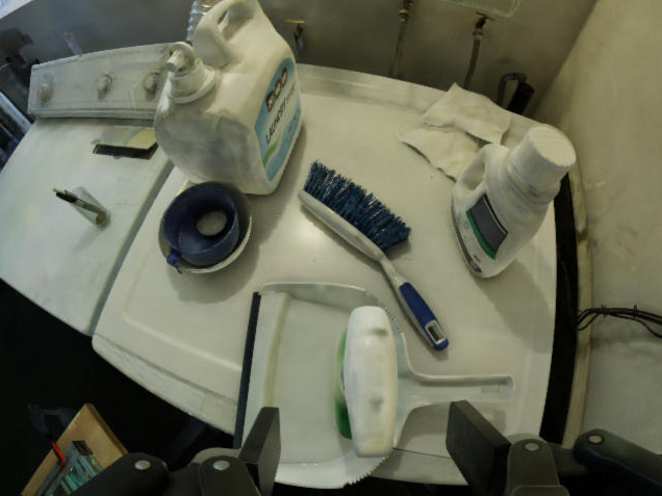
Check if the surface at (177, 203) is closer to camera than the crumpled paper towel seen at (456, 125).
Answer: yes
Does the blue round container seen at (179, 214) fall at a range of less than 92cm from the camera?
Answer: yes
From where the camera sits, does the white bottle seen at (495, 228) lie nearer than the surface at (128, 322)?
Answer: yes
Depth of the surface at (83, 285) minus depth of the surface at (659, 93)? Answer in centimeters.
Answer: 23cm
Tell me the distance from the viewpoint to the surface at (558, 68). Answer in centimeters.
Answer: 68cm
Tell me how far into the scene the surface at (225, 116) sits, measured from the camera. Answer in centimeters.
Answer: 35cm
